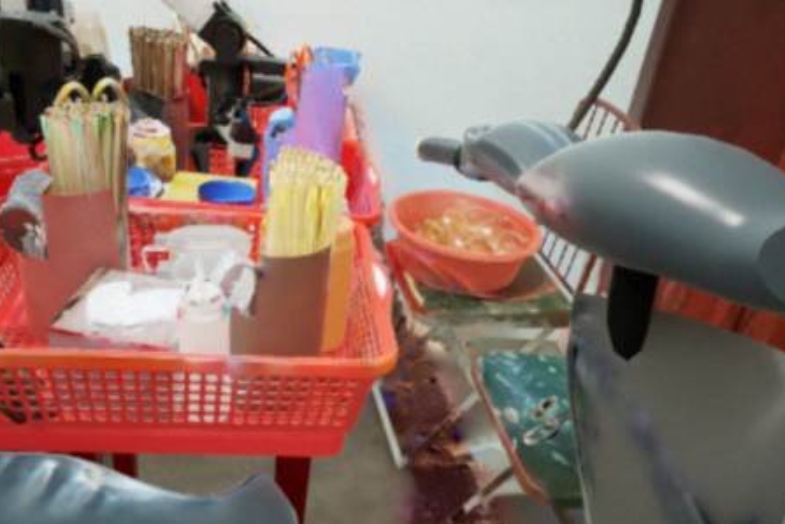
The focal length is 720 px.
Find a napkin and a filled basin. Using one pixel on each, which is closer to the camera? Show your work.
Napkin: pixel (109, 312), depth ≈ 71.7 cm
Filled basin: pixel (499, 240), depth ≈ 164.8 cm
Compare the depths: 71.7 < 164.8
Answer: napkin
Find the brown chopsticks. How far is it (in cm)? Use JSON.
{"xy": [165, 50], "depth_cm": 104.8}
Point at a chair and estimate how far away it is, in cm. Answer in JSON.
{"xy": [525, 292], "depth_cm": 160.0}
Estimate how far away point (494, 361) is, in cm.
133.1
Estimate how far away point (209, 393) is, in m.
0.71
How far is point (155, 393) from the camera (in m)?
0.70
